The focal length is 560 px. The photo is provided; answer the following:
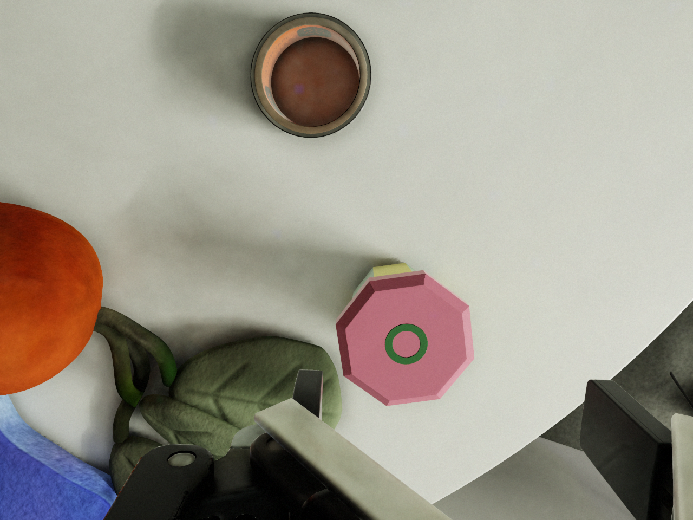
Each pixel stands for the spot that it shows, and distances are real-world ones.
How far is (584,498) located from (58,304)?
1270 millimetres

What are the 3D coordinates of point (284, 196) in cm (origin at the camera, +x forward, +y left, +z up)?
(24.9, 2.8, 2.8)

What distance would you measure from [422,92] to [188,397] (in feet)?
0.551

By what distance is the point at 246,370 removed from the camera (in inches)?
9.82

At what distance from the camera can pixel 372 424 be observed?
0.272m

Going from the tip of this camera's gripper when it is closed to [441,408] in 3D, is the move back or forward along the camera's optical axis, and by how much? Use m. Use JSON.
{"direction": "forward", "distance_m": 0.102}

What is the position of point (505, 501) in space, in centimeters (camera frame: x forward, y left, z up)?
(107.4, -30.6, -46.5)

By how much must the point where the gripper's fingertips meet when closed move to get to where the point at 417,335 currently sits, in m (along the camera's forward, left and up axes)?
(0.035, 0.005, 0.012)

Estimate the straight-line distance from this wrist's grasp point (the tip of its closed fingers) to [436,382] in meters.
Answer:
0.040

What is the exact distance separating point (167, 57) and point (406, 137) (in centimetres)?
10.8

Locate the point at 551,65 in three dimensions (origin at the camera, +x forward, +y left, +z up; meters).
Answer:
(0.237, -0.087, 0.083)

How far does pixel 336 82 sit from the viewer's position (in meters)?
0.239

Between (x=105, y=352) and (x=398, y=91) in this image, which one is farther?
(x=105, y=352)

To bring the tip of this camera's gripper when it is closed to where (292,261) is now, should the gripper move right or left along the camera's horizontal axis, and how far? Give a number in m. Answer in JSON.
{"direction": "left", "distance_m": 0.055}

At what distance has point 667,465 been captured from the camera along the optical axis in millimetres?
120

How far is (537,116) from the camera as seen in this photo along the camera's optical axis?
242 millimetres

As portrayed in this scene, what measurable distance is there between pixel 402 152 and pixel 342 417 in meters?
0.130

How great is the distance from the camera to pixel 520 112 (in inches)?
9.50

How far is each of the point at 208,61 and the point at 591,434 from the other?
0.660 feet

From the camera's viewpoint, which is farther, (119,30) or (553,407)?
(553,407)

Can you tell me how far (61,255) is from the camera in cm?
20.8

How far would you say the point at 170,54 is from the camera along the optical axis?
237mm

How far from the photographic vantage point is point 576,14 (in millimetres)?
233

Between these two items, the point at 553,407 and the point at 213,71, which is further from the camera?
the point at 553,407

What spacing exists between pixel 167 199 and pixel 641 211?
21.3 cm
